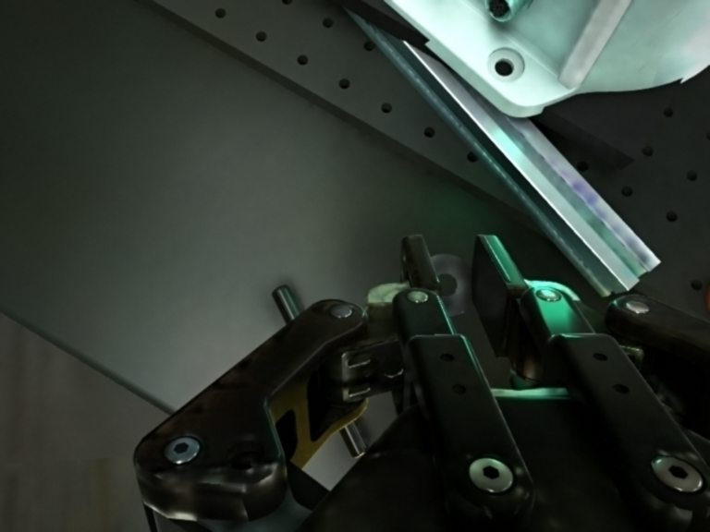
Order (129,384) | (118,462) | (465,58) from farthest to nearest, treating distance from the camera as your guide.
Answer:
(118,462) > (129,384) > (465,58)

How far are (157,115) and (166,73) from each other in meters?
0.025

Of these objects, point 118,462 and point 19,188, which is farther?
point 118,462

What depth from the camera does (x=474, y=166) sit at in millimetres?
274

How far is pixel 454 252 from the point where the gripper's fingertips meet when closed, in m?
0.111

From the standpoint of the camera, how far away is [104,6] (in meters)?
0.300

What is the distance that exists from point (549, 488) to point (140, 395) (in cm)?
23.1

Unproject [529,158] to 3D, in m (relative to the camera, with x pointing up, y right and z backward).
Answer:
(0.051, 0.082, -0.256)

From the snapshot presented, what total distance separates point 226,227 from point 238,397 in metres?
0.195

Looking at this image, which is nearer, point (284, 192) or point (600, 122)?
point (600, 122)

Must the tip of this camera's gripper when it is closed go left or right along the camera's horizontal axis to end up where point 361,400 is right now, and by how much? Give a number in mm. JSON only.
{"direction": "left", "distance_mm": 28}

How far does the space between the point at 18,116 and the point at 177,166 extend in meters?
0.090

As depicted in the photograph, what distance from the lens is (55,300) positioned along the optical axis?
271 millimetres

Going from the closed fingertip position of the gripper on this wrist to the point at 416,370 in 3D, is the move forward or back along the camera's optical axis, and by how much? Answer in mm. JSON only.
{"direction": "back", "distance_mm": 76}

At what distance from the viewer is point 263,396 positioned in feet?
0.313

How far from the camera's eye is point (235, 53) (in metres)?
0.287

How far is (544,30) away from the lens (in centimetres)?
22.5

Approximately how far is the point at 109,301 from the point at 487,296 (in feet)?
0.655

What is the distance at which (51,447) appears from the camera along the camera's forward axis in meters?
1.127

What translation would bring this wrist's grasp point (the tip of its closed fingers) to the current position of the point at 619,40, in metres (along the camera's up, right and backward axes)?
(0.085, 0.071, -0.033)

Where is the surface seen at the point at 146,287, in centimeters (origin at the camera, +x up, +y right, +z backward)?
(-1.1, -10.5, -27.3)

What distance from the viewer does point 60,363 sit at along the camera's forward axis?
1157mm

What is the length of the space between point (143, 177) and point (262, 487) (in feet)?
0.785

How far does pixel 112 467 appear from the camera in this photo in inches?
44.15

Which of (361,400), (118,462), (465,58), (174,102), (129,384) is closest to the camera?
(361,400)

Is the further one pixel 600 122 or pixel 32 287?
pixel 32 287

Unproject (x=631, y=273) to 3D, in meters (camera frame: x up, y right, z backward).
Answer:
(-0.003, 0.123, -0.240)
